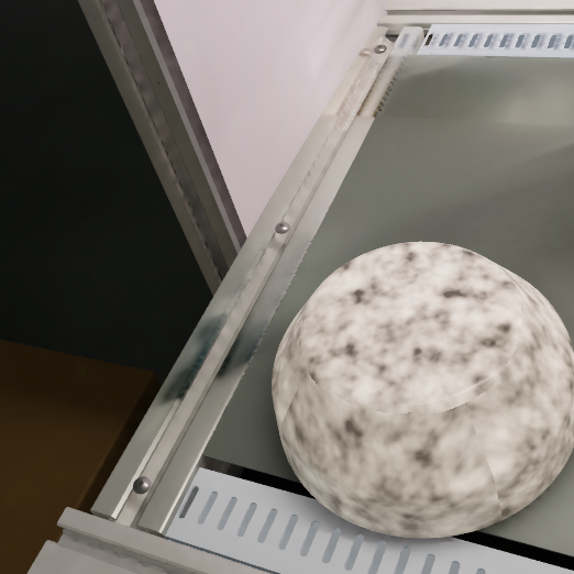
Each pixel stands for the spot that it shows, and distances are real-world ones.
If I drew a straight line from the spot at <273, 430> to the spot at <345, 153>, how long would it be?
approx. 8.5 in
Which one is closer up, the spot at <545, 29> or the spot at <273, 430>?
the spot at <273, 430>
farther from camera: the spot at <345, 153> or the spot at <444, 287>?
the spot at <345, 153>
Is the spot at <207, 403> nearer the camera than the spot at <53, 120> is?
yep
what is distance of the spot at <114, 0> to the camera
approx. 17.6 in
